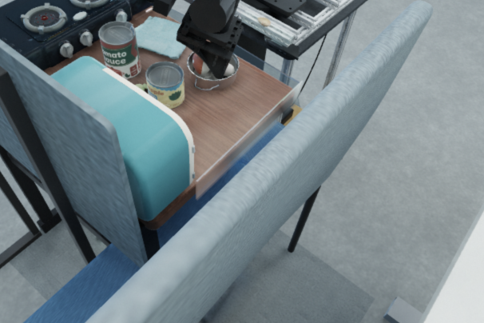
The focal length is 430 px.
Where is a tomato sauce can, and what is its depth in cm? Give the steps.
Location: (124, 53)
Edges: (103, 54), (137, 46)
Size in the image = sqrt((137 - 103)**2 + (54 - 46)**2) = 35 px
True size ~ 6.4 cm
Depth = focal length * true size / size in the image = 430 * 6.4 / 35 = 78.6 cm
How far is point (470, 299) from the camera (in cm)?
56.8
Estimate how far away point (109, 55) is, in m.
0.769
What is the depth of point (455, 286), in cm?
57.7
